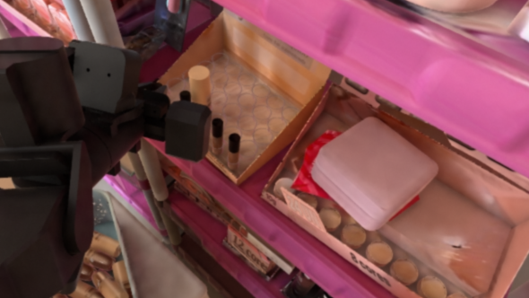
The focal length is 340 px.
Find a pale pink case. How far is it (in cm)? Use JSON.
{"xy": [351, 174], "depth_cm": 35.8}
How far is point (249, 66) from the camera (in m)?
0.563
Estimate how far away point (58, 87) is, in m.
0.230
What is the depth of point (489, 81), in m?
0.150
